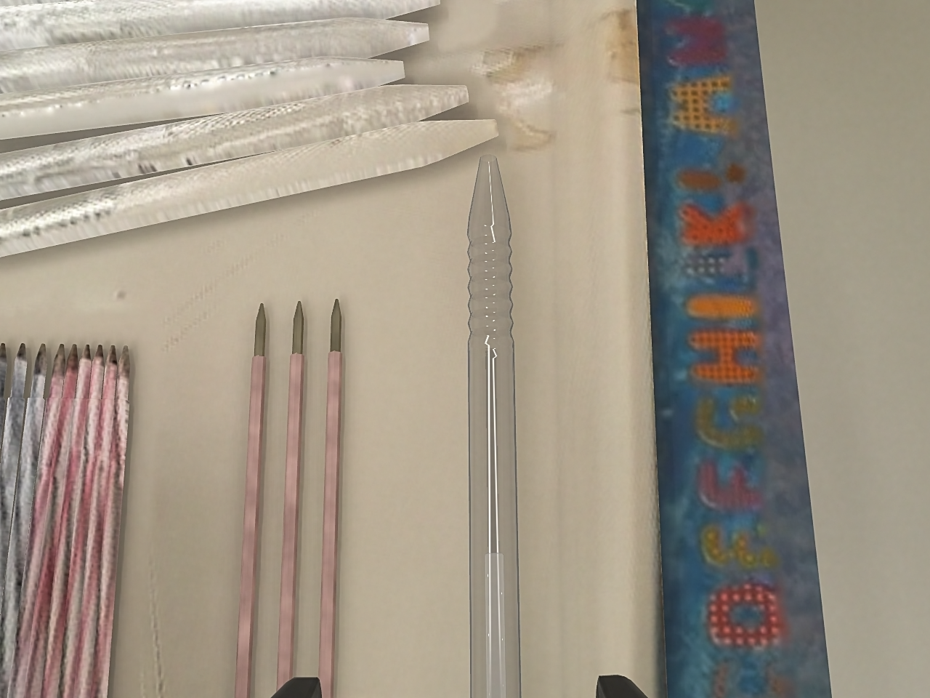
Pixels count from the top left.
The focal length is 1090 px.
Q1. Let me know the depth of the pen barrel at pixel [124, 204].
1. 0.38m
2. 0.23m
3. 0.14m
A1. 2

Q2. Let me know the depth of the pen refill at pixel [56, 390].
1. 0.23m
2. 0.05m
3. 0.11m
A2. 1

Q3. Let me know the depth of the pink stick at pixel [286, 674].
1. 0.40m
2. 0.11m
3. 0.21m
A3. 3

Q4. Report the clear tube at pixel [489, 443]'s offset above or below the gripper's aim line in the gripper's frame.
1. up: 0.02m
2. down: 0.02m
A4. 2

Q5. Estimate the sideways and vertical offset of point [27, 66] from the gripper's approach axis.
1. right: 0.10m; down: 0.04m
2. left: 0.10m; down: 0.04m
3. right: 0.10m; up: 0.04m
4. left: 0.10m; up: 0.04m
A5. 4

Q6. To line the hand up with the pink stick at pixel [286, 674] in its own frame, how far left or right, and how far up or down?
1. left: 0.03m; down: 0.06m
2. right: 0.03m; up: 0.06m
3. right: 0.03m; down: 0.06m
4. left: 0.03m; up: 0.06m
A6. 1

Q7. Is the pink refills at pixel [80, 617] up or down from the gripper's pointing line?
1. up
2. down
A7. 2

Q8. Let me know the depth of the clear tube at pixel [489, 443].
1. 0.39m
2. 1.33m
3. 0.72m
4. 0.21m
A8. 4

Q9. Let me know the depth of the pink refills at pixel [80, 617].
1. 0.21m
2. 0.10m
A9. 1

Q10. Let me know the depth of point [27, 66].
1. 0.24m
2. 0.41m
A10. 1

